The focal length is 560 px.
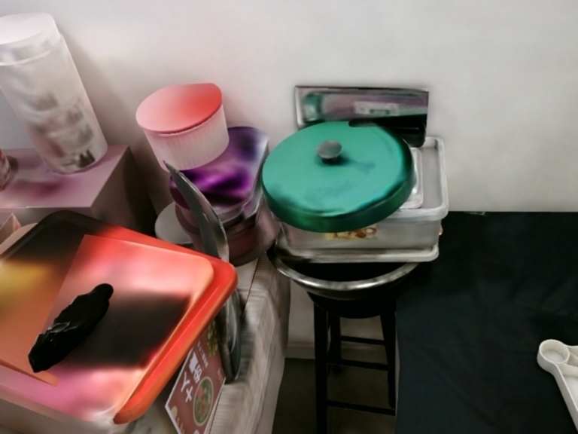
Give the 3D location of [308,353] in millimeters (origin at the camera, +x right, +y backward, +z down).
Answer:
(75, -2200, 534)

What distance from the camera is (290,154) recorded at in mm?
1383

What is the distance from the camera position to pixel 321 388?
1753 millimetres

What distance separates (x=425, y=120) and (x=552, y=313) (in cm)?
54.8

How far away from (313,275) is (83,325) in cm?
67.5

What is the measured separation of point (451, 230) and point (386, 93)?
1.467ft

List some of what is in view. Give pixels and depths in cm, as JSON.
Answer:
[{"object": "green pot lid", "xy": [311, 194], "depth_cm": 126.5}, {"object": "flat rectangular panel", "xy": [348, 103], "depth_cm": 141.0}]

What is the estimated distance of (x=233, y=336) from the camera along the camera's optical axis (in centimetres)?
125.5

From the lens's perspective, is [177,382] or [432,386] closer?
[177,382]

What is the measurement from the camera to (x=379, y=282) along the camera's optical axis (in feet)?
4.339

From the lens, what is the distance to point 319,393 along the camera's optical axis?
177.3 centimetres

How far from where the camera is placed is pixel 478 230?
1.546m

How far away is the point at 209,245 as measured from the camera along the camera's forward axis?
47.95 inches

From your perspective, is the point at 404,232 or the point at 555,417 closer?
the point at 555,417

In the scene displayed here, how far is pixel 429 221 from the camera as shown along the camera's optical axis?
4.254ft

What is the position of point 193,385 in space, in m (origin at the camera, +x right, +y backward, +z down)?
(-0.192, -1.122, 0.337)

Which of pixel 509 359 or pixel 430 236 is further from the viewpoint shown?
pixel 430 236

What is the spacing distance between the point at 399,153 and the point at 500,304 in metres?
0.443
